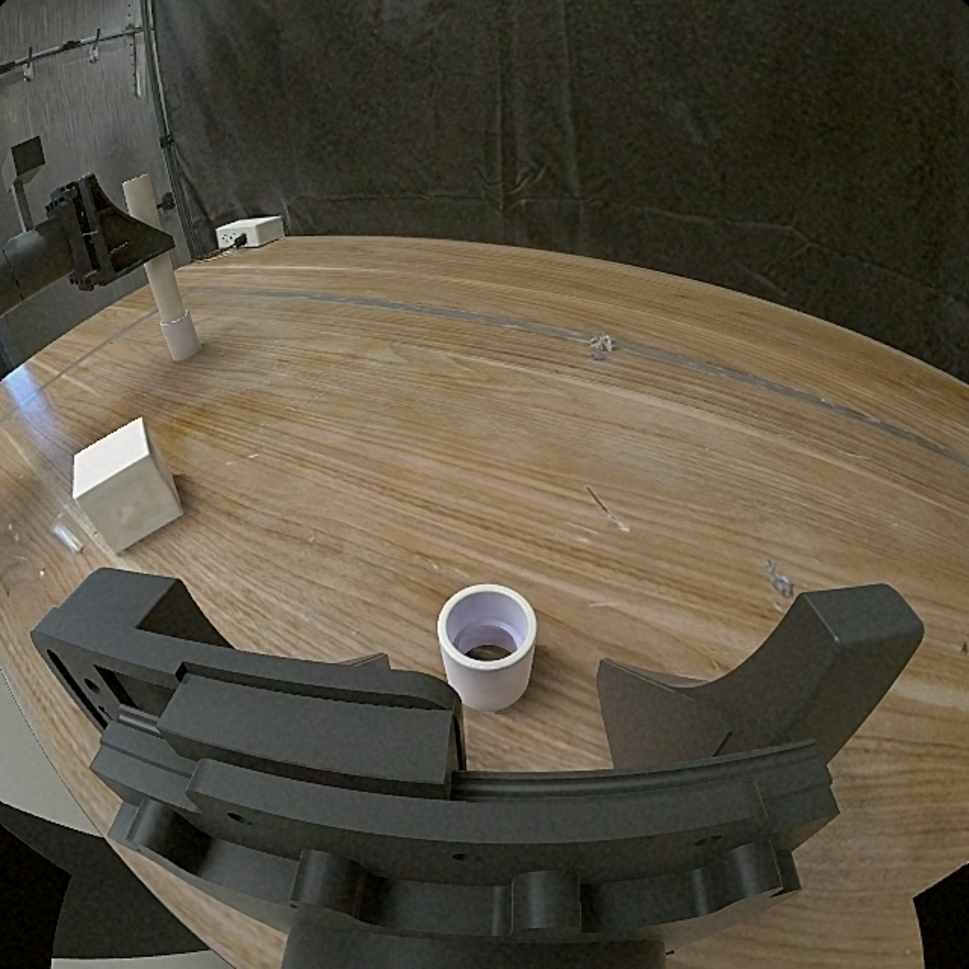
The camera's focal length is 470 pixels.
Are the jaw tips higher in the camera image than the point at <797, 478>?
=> No.
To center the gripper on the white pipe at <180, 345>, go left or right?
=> Left.
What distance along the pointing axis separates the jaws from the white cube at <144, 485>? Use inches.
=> Approximately 3.1 inches.
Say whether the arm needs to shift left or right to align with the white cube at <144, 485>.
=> Left.
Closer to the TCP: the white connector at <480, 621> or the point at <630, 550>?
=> The white connector at <480, 621>.
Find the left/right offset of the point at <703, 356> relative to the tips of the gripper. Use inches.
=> Right by 7.1 inches.
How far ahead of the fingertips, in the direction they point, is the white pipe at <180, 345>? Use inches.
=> Approximately 11.4 inches.
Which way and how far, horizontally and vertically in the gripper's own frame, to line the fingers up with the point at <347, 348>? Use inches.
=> Left by 5.4 inches / up by 2.1 inches.
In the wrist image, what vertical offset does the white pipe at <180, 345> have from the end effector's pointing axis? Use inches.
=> Up by 2.8 inches.
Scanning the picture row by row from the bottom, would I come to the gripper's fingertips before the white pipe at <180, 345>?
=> Yes.
